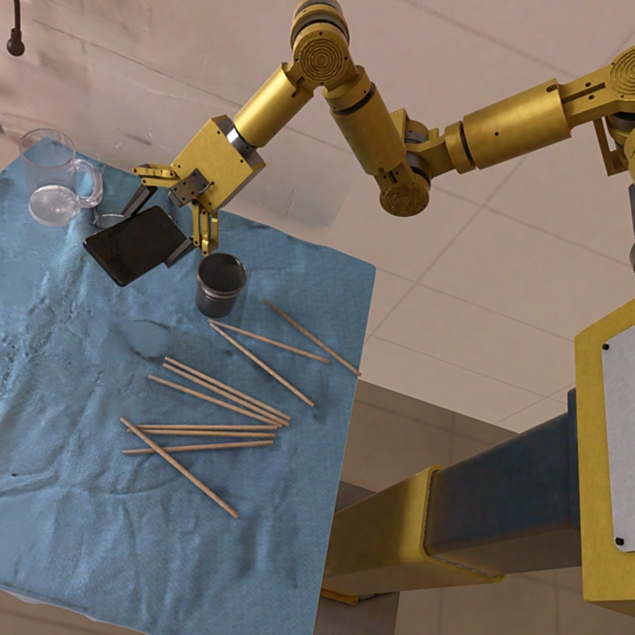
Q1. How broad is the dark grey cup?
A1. 7.9 cm.

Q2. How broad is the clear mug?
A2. 11.3 cm.

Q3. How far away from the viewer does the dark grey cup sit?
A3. 89.5 cm.

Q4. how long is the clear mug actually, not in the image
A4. 16.1 cm.

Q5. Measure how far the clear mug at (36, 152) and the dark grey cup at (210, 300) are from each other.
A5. 37.9 cm.

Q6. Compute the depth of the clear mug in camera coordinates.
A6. 88.7 cm.

